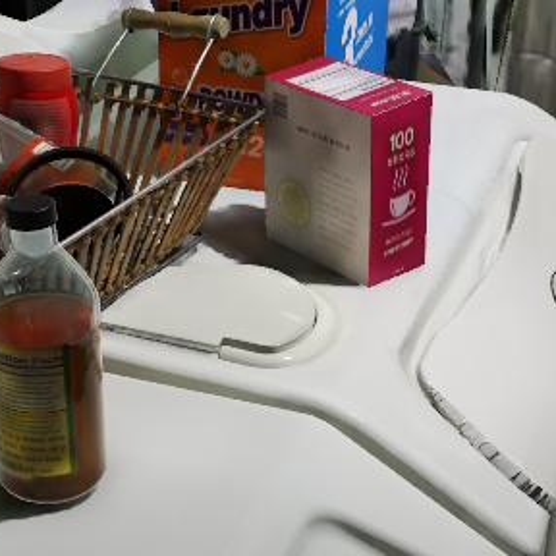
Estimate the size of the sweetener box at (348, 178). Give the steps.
True span ≈ 17.2 cm
Edges: (348, 64), (348, 277)
Span in pixels = 277 - 64 = 213 px
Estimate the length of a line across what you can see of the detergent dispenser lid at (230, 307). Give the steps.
True span ≈ 14.8 cm
Edges: (117, 299), (314, 313)
Span in pixels = sqrt((314 - 117)^2 + (313 - 299)^2) = 197 px
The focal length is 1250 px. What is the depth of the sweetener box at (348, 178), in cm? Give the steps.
Distance from the camera = focal length * true span / span in pixels = 1250 * 17.2 / 213 = 100.9 cm
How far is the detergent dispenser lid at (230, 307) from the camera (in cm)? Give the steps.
Distance from the camera = focal length * true span / span in pixels = 1250 * 14.8 / 197 = 93.9 cm
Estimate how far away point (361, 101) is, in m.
0.943
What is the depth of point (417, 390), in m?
0.901
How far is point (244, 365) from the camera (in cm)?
88.6
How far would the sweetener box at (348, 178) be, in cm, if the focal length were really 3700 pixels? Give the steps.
Distance from the camera = focal length * true span / span in pixels = 3700 * 17.2 / 213 = 298.8 cm
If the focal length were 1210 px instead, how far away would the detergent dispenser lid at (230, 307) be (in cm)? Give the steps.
Distance from the camera = focal length * true span / span in pixels = 1210 * 14.8 / 197 = 90.9 cm
